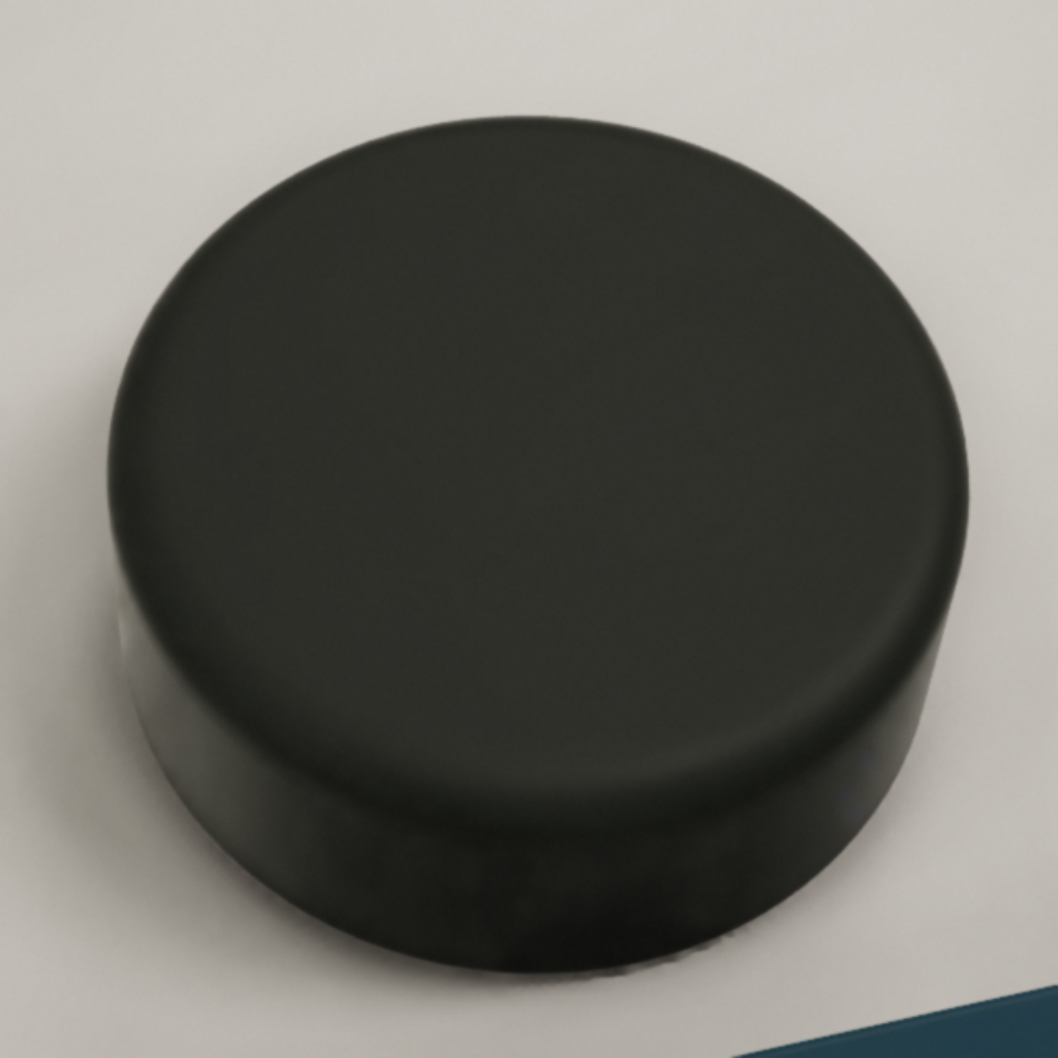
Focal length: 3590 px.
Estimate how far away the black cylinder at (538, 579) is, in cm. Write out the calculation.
Real span ~ 12.8 cm
Endpoints: (538, 115), (538, 973)
Span in pixels = 973 - 115 = 858 px
Distance from the camera = focal length * real span / span in pixels = 3590 * 12.8 / 858 = 53.6 cm
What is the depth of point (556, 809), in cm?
47.9
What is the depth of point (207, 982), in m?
0.52
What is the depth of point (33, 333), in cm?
57.7
